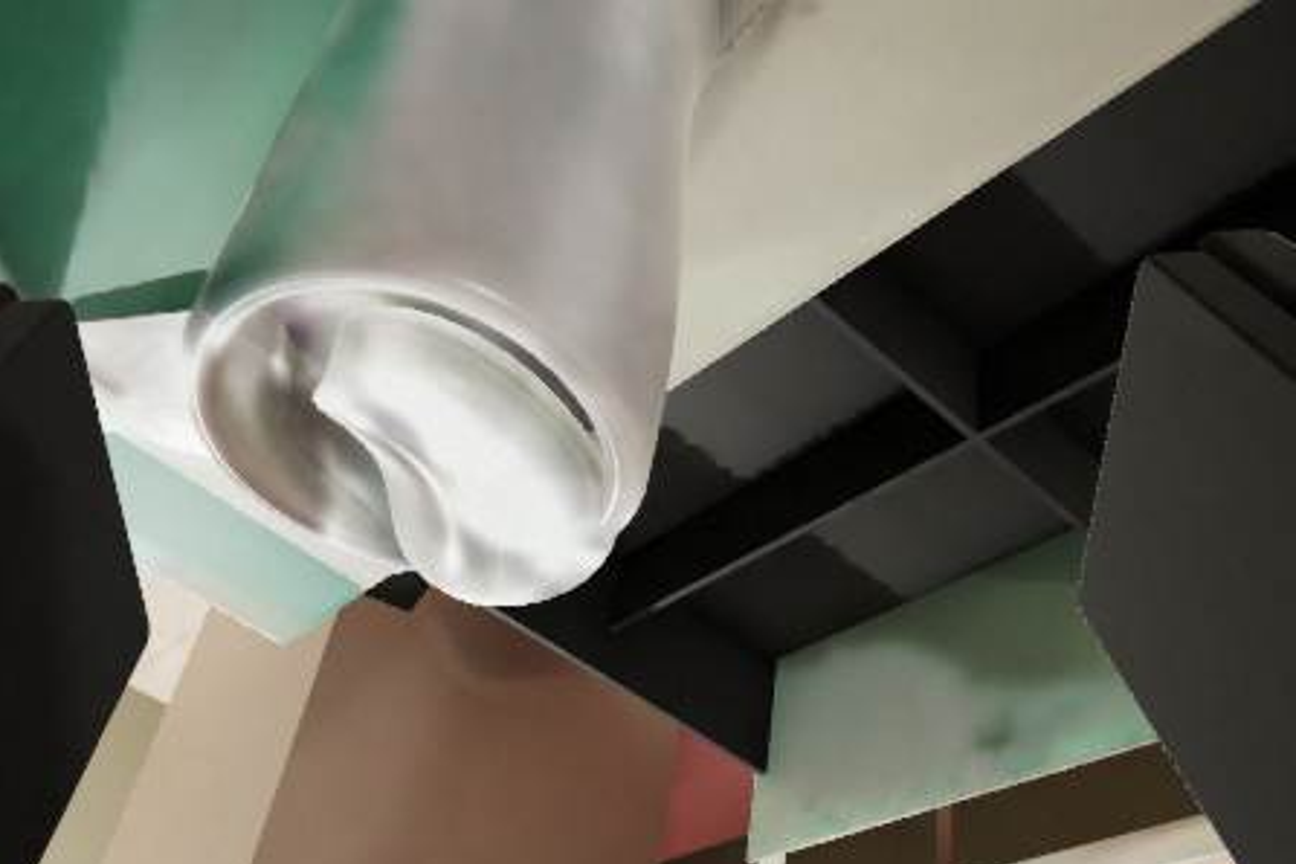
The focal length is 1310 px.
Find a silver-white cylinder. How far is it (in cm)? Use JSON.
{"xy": [430, 216], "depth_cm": 14.5}
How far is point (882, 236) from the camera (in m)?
0.25
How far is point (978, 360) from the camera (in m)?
0.40
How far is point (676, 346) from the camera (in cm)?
28.6
